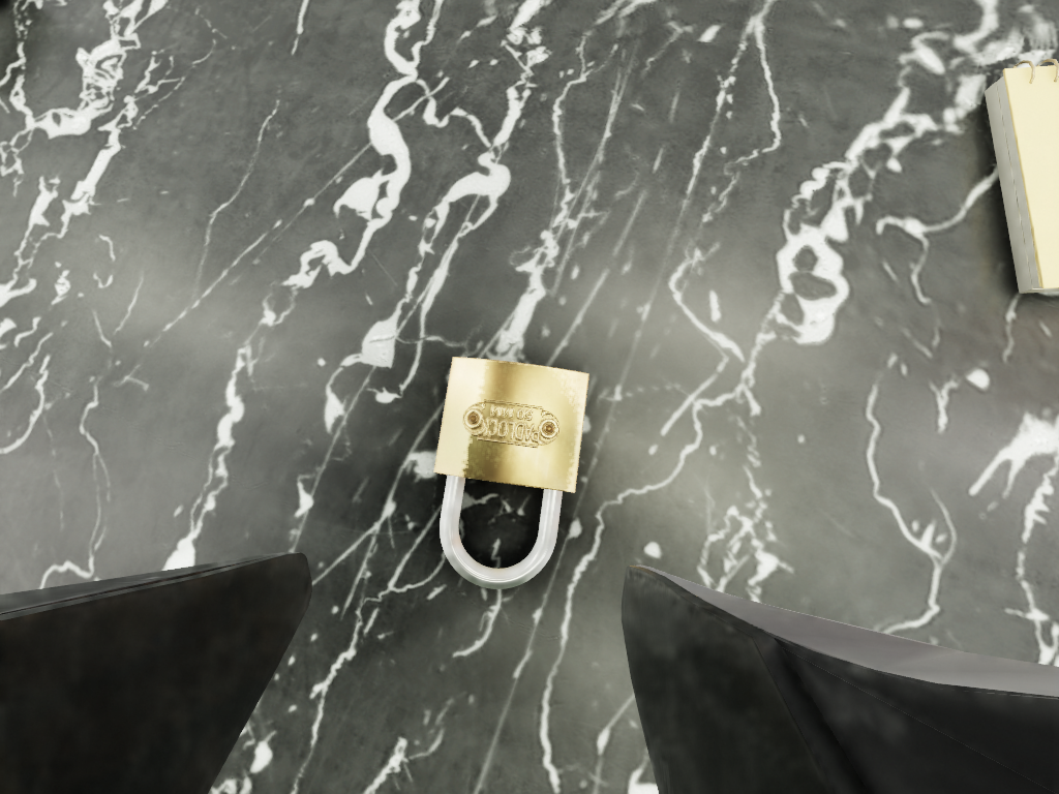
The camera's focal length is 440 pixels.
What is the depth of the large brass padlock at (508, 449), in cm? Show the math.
Physical size: about 7.2 cm
Edge pixels: (491, 588), (519, 363)
Apparent size = sqrt((519 - 491)^2 + (588 - 363)^2) = 227 px
Distance from the camera = focal length * physical size / apparent size = 440 * 7.2 / 227 = 14.0 cm
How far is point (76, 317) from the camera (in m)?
0.18
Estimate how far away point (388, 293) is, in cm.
17.0
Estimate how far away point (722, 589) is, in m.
0.15
